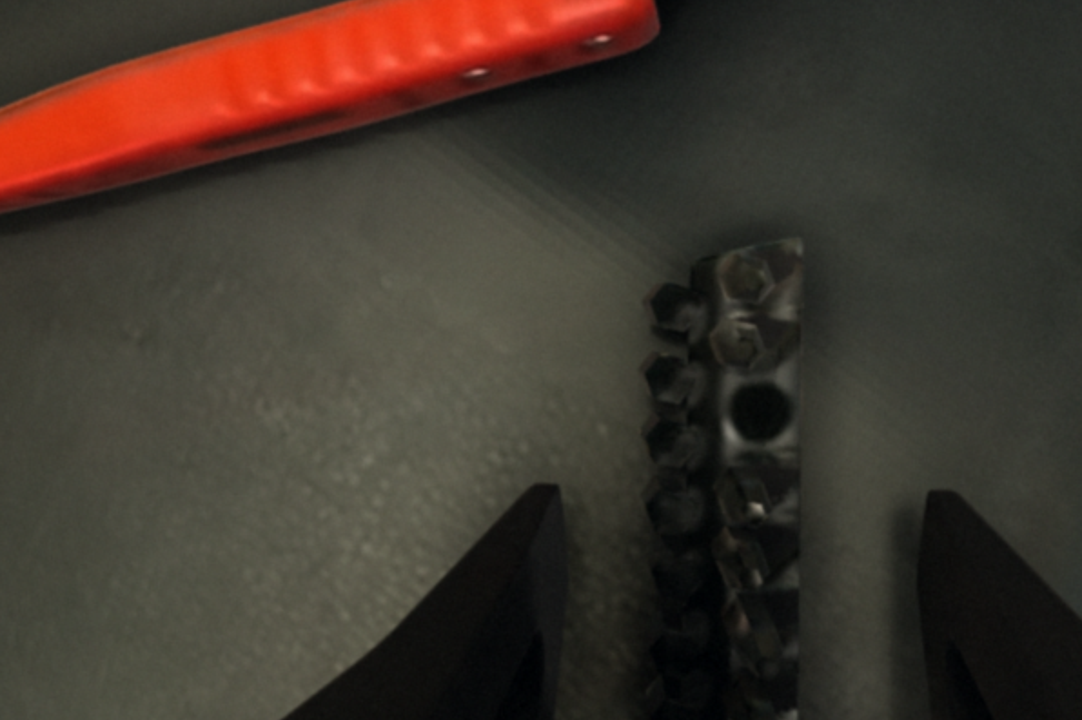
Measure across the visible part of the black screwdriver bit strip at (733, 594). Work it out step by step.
True size ≈ 1.7 cm
Endpoints: (659, 594), (800, 594)
Apparent size = 800 - 659 = 141 px
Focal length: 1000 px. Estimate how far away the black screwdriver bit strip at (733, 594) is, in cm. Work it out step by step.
Depth = focal length × true size / apparent size = 1000 × 1.7 / 141 = 12.1 cm
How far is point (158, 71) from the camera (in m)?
0.116
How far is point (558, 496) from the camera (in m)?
0.107
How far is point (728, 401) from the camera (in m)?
0.121
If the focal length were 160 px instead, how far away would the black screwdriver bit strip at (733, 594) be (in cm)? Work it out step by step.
Depth = focal length × true size / apparent size = 160 × 1.7 / 141 = 1.9 cm
